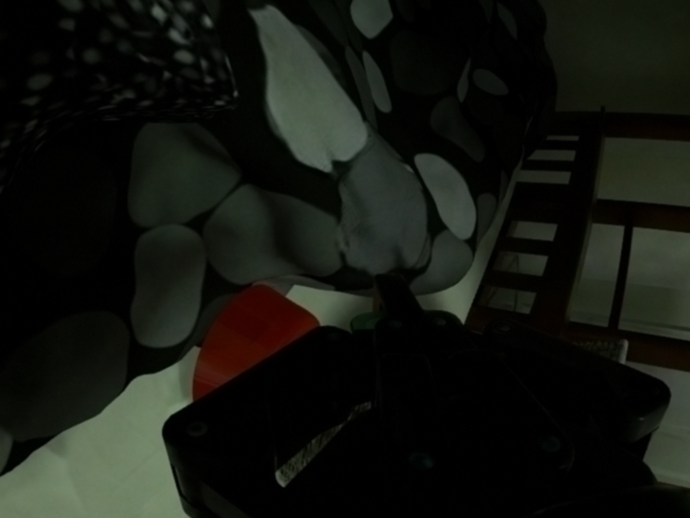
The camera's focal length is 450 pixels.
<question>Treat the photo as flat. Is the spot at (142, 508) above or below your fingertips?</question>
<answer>Below.</answer>
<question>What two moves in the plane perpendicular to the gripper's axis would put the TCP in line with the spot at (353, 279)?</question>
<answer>10 millimetres to the right and 61 millimetres down.</answer>
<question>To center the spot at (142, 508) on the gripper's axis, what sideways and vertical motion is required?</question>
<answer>161 millimetres to the left and 233 millimetres down.</answer>
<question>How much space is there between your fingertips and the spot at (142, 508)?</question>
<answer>About 293 millimetres.</answer>
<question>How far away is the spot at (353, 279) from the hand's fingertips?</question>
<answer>About 169 millimetres.</answer>
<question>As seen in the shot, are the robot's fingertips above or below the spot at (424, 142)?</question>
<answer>Below.</answer>
